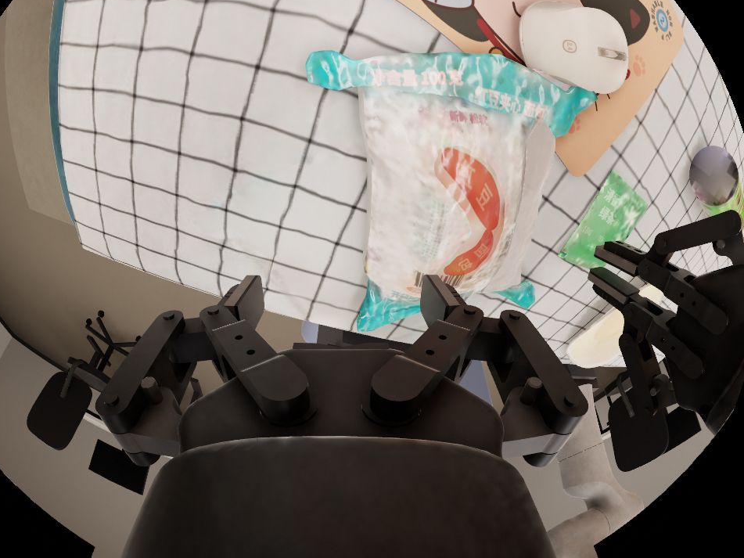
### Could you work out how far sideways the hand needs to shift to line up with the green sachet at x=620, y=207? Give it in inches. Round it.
Right 10 in

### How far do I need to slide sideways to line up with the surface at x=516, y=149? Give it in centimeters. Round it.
Right 10 cm

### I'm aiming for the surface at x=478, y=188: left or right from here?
Right

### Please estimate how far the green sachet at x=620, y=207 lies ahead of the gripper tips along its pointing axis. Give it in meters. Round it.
0.04 m

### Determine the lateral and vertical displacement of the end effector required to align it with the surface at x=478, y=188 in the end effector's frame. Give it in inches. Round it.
Right 3 in; up 2 in

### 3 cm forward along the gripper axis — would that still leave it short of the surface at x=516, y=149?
No

